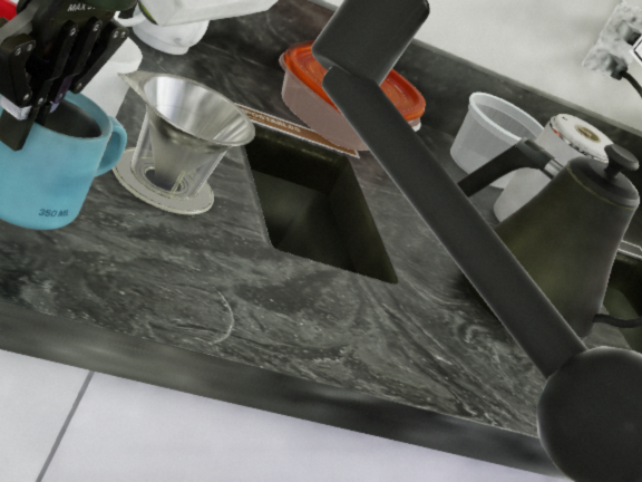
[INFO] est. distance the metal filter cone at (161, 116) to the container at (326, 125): 35.4 cm
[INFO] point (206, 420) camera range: 91.4 cm
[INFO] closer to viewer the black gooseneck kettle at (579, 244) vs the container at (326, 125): the black gooseneck kettle
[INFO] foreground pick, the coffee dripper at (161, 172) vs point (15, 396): point (15, 396)
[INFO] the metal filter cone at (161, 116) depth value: 95.5 cm
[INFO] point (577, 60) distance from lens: 150.8 cm
